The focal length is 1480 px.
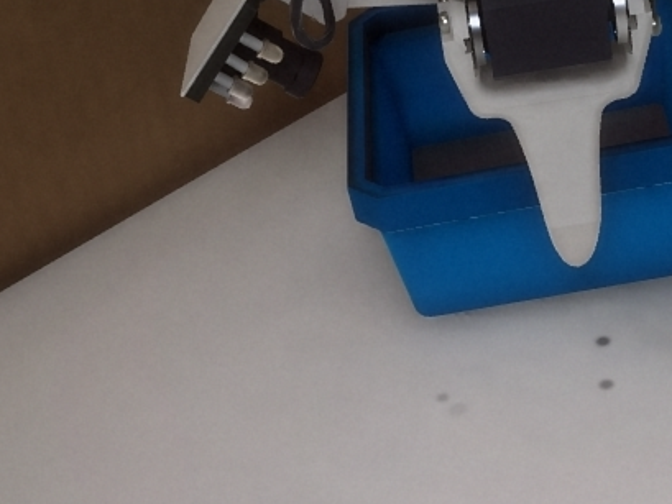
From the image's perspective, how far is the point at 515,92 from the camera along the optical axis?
0.359 meters

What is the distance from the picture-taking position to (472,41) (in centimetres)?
36.7

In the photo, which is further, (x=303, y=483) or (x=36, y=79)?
(x=36, y=79)

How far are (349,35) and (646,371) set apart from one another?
15.4cm

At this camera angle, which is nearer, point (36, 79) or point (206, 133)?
point (36, 79)

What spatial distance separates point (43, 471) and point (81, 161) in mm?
125

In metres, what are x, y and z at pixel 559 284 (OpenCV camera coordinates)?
(0.068, 0.010, 0.445)

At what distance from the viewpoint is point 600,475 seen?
38.8 cm

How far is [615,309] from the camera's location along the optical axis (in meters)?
0.438

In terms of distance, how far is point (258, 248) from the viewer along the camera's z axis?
1.648ft

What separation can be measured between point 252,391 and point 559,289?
0.098 m

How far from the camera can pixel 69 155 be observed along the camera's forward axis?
20.26 inches

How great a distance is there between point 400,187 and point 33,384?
141mm

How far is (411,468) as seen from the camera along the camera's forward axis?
0.406 m

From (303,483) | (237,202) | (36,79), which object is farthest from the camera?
(237,202)

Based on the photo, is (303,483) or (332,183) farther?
(332,183)

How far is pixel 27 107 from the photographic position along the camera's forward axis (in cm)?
49.5

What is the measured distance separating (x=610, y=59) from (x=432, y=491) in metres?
0.126

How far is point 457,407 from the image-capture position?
420 millimetres

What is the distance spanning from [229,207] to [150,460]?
12.2 centimetres

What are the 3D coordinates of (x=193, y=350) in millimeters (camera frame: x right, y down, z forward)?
(-45, 31, 468)

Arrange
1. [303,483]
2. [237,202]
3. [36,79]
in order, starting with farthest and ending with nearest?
[237,202] → [36,79] → [303,483]

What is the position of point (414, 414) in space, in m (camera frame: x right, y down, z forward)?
(0.023, 0.047, 0.422)
